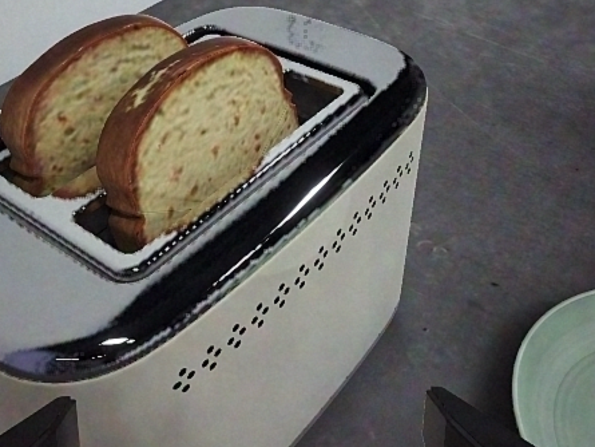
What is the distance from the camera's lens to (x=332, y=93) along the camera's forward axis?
0.324m

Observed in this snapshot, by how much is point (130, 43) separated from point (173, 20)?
513mm

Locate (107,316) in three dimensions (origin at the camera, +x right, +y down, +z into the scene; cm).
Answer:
(-6.1, 3.0, 21.3)

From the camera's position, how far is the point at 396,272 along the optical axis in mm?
384

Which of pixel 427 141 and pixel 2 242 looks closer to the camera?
pixel 2 242

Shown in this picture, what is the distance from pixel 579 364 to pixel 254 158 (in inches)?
9.64

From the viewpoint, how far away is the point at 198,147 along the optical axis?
0.890ft

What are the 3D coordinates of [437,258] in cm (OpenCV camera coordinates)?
(10.0, 2.5, 48.4)

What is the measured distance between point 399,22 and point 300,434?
54.0 cm

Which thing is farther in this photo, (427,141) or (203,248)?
(427,141)

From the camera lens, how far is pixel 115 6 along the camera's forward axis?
762mm

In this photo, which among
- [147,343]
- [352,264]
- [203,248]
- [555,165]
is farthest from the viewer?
[555,165]

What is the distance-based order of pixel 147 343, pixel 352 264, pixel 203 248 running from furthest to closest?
pixel 352 264 > pixel 203 248 > pixel 147 343

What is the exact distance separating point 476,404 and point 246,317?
0.203m

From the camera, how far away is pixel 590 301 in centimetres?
42.3

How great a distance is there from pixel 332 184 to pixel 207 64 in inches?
2.69

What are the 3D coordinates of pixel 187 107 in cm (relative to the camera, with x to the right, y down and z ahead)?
(-4.3, -4.5, 26.0)

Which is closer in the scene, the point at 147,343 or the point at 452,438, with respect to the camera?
the point at 452,438

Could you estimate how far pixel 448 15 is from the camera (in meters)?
0.769

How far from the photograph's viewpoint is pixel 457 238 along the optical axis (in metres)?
0.499

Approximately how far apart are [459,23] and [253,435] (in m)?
0.587

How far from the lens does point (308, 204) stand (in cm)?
25.9

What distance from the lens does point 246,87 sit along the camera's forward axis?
0.284 meters
